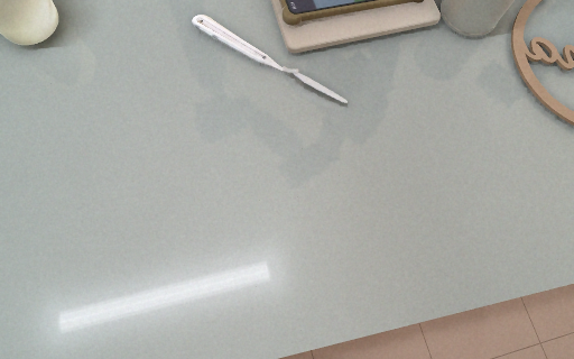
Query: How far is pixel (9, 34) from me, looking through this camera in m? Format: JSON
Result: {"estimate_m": 0.415}
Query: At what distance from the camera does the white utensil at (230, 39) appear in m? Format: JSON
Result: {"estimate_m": 0.446}
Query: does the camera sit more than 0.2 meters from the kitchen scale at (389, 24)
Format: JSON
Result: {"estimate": true}
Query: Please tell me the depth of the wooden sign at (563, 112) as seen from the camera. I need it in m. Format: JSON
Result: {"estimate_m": 0.438}
